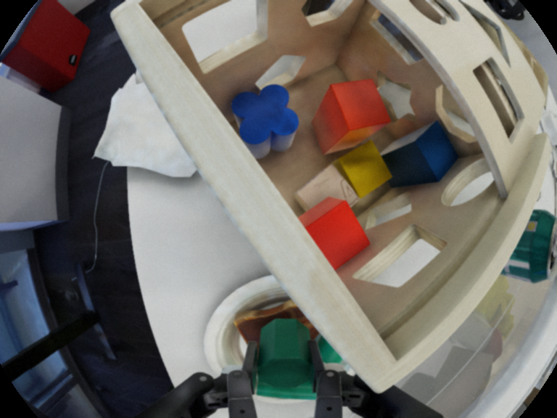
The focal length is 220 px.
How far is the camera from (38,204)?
0.639 meters

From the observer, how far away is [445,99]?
167 mm

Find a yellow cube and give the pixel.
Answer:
(366,163)

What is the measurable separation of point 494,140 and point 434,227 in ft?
0.147

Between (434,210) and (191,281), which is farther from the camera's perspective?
(191,281)

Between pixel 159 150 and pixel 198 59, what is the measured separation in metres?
0.105

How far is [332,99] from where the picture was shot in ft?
0.363

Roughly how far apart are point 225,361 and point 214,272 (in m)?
0.089

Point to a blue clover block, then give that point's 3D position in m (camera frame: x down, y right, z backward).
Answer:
(260,112), at (-0.058, -0.011, -0.123)

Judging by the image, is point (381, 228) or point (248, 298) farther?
point (248, 298)

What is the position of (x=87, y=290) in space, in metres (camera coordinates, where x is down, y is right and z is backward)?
(0.439, -1.028, -0.805)

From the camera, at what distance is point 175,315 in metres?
0.176

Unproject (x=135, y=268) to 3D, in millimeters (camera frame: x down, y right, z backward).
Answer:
(297, -712, -903)

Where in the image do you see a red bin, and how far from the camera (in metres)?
[69, 76], 0.808 metres

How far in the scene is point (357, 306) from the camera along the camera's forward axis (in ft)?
0.124

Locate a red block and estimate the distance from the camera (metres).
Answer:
(336, 123), 0.118 metres

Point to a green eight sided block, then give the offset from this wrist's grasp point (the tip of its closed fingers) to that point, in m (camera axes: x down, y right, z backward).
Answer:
(277, 361), offset (-0.011, -0.004, 0.025)

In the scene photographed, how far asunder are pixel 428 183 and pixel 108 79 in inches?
61.30

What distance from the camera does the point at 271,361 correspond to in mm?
114

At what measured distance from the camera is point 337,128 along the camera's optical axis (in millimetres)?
120

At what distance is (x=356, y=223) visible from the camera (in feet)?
0.351

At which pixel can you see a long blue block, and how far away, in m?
(434, 149), 0.109 m

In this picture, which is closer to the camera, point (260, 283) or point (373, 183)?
point (373, 183)
